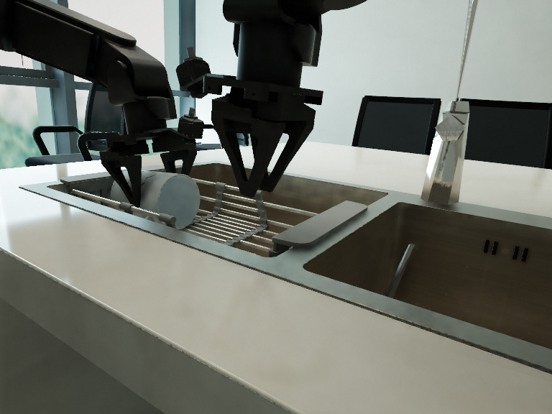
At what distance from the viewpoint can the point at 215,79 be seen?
0.29 m

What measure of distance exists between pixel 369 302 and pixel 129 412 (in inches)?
34.39

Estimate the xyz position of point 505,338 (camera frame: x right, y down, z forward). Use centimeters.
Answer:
(13.9, 8.0, 22.3)

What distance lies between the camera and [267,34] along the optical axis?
28.9 cm

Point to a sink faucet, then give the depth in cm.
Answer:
(453, 117), 50.6 cm

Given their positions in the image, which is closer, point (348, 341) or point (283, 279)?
point (348, 341)

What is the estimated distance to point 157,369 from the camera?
21.6 cm

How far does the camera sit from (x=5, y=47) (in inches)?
19.95

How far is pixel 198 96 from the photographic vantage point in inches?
14.52

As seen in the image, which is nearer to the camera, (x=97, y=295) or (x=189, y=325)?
(x=189, y=325)

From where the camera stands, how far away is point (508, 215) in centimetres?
51.2

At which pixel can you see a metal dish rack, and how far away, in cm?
(330, 221), 41.7 cm

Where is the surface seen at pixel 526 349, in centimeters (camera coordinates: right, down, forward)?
(14.5, 8.3, 21.3)

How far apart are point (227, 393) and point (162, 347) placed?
0.05 meters

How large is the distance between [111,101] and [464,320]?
597 millimetres

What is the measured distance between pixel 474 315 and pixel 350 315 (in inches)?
14.90

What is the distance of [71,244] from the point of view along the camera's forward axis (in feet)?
1.07

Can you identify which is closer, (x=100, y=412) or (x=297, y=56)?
(x=297, y=56)

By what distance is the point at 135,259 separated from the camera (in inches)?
12.00
